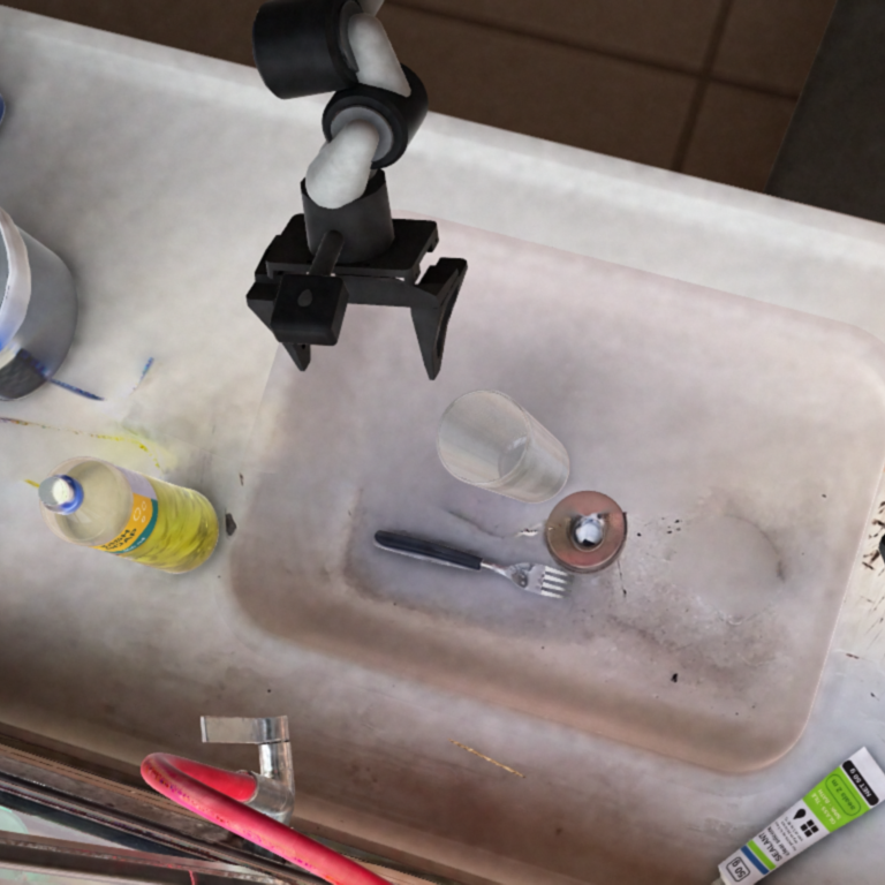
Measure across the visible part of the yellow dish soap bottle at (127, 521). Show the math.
Physical size ≈ 6.0 cm
Edge pixels: (117, 556), (142, 473)
Apparent size = √((142 - 117)² + (556 - 473)²) = 87 px
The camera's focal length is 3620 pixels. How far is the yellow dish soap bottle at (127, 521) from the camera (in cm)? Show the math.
Distance from the camera = focal length · physical size / apparent size = 3620 · 6.0 / 87 = 249.7 cm
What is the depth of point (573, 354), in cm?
267.4
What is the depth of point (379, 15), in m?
3.618
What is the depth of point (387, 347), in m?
2.711
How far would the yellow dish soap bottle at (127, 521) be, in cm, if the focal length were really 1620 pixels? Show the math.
Distance from the camera = focal length · physical size / apparent size = 1620 · 6.0 / 87 = 111.7 cm
